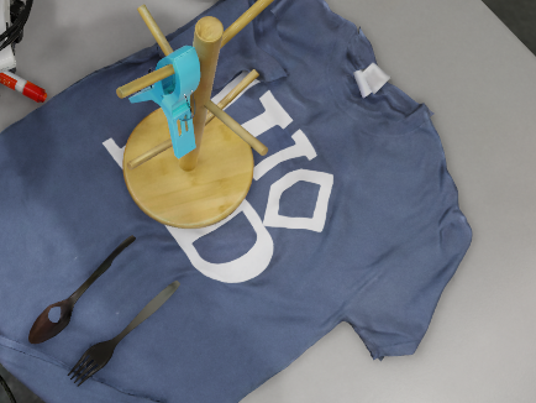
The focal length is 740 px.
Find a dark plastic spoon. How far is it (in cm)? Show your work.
Position in the image: (37, 330)
Opposite edges: (30, 342), (135, 237)
Size in the image = √((135 - 30)² + (342 - 237)²) = 148 px
Physical size ≈ 18.0 cm
Depth = focal length · physical size / size in the image = 740 · 18.0 / 148 = 90.0 cm
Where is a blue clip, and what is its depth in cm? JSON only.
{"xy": [178, 82], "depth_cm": 61.9}
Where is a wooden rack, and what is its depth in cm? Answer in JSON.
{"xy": [162, 177], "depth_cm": 91.7}
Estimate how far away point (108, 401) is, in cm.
86.5
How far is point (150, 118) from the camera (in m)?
0.930
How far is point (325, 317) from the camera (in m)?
0.896
